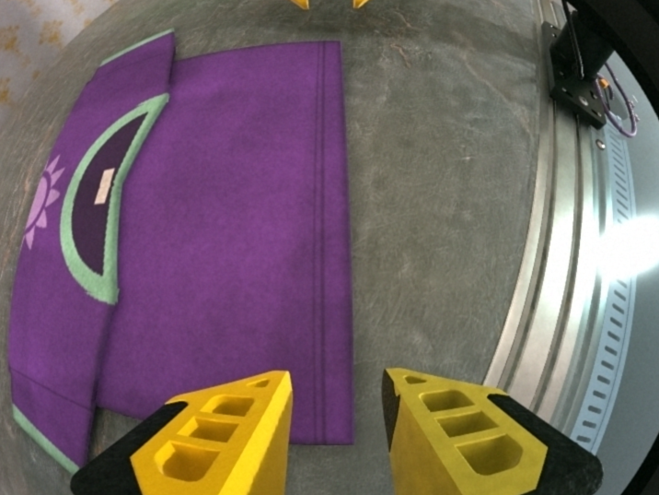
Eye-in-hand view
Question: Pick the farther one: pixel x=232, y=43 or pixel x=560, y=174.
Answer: pixel x=232, y=43

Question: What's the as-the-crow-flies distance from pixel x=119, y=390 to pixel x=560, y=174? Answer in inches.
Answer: 13.3

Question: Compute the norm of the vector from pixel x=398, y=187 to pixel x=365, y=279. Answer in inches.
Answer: 2.3

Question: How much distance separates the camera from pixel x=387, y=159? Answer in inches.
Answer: 6.8

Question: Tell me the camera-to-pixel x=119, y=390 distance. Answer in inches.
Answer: 5.0

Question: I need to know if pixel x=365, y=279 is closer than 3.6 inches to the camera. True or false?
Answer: false

